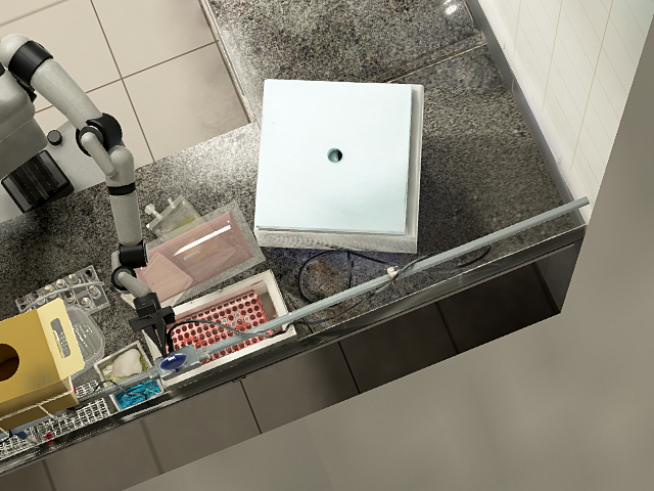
In this picture, how far from the camera is the white water bath at (266, 283), in m? Leave out the unit.
4.60
Find the distance between the white water bath at (266, 283) and the clear saline bag at (174, 217). [m] Leave out the unit.
0.34
Measure how far the surface at (266, 30) and the red tube rack at (250, 306) are from each other. [m] Leave out the unit.
0.75
